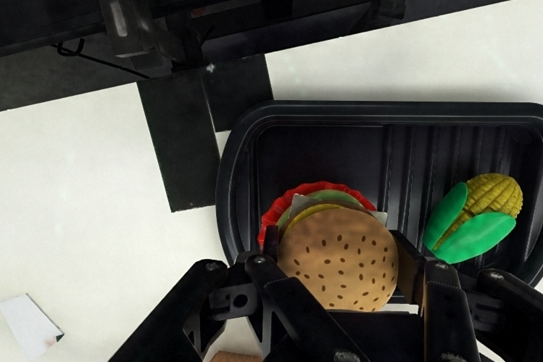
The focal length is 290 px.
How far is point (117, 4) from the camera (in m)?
0.15
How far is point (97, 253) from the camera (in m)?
0.24
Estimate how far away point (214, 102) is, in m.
0.22
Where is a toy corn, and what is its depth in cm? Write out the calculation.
Location: (454, 226)
Endpoints: (435, 256), (513, 178)
Apparent size = √((513 − 435)² + (256 − 178)²) = 110 px
Physical size ≈ 7.5 cm
Distance = focal length × physical size / apparent size = 290 × 7.5 / 110 = 19.8 cm
